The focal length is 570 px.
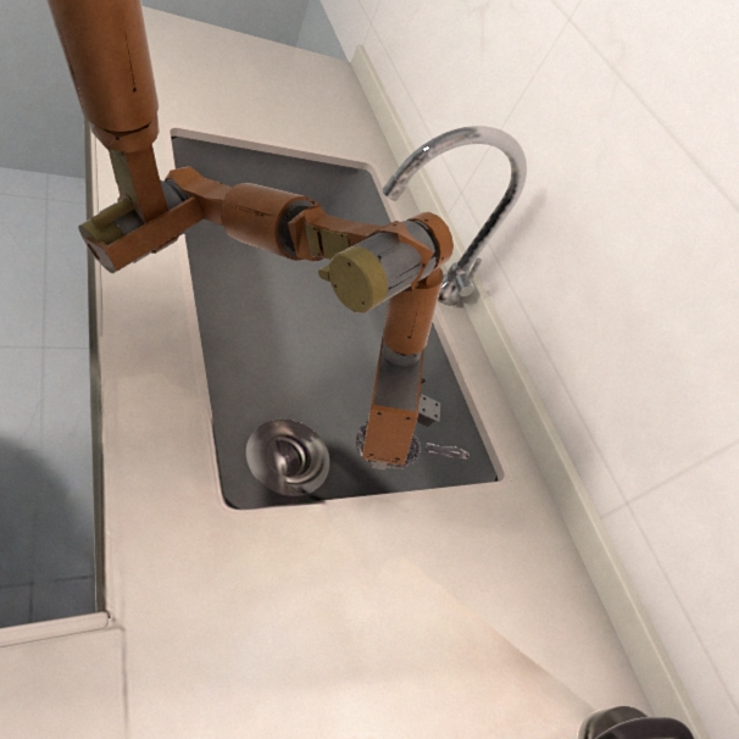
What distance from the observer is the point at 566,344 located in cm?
81.7

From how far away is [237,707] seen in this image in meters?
0.51

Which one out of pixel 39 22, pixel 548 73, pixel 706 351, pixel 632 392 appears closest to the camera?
pixel 706 351

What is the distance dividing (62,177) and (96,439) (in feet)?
5.46

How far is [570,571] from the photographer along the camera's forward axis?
74.7cm

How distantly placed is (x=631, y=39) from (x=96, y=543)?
0.85 meters

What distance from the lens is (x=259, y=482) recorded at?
87.1cm

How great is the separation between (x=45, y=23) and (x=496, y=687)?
1.89 metres

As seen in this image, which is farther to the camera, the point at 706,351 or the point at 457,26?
the point at 457,26

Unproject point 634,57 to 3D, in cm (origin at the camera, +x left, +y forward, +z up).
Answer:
(-32.9, 72.8, 38.7)

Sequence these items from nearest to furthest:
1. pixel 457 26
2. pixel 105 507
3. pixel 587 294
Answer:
pixel 105 507 → pixel 587 294 → pixel 457 26

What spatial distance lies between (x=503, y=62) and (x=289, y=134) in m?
0.41

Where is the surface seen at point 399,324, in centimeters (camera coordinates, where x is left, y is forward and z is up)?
(-2.6, 51.5, 4.0)

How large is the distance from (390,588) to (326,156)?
828 millimetres

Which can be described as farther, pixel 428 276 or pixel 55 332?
pixel 55 332

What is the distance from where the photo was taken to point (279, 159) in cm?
110.2

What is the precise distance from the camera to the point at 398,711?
0.56m

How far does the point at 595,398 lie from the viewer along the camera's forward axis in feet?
2.53

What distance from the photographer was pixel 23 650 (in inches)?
18.39

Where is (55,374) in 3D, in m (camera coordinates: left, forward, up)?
(0.834, 1.472, -0.015)

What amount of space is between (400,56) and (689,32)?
2.277 ft

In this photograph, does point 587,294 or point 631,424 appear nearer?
point 631,424

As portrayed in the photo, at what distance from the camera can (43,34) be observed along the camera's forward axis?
1558 mm
